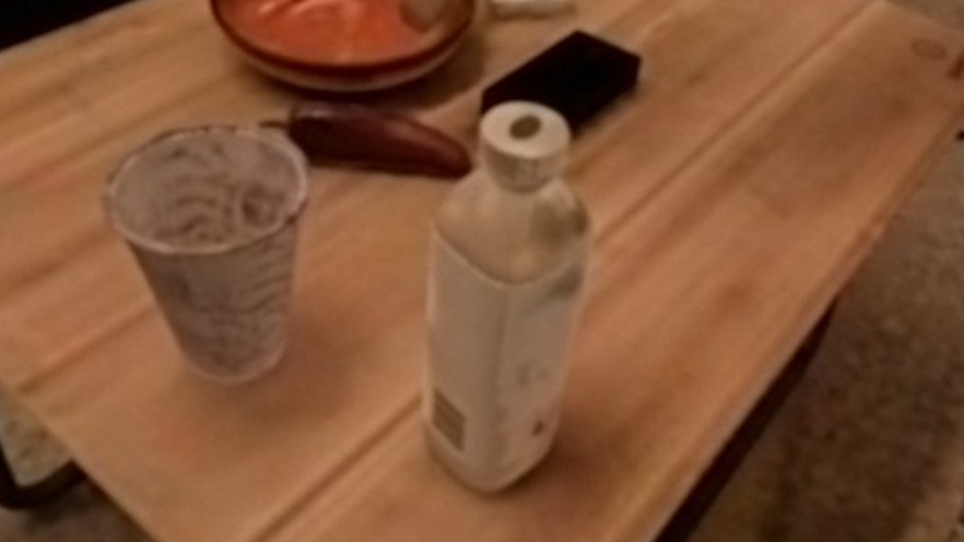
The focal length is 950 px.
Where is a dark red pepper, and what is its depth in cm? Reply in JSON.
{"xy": [345, 131], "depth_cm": 64.7}
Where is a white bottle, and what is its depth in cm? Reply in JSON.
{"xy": [505, 362], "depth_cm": 40.9}
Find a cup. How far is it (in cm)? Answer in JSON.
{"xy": [199, 271], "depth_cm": 44.0}
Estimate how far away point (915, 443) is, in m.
1.092
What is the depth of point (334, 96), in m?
0.729
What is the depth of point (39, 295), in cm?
55.4
